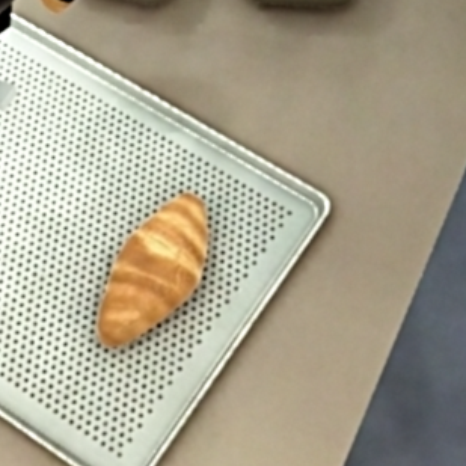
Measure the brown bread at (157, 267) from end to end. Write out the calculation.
Real size ~ 13.1 cm
Edges: (96, 329), (206, 219)
Size in pixels = sqrt((206 - 96)**2 + (329 - 219)**2) = 156 px
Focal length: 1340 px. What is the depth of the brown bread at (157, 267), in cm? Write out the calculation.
Distance from the camera = focal length * real size / size in pixels = 1340 * 13.1 / 156 = 112.5 cm
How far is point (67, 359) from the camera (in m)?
1.12
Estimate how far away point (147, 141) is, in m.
1.23
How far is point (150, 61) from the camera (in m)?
1.27
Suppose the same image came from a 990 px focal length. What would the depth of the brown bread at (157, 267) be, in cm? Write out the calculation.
Distance from the camera = focal length * real size / size in pixels = 990 * 13.1 / 156 = 83.1 cm
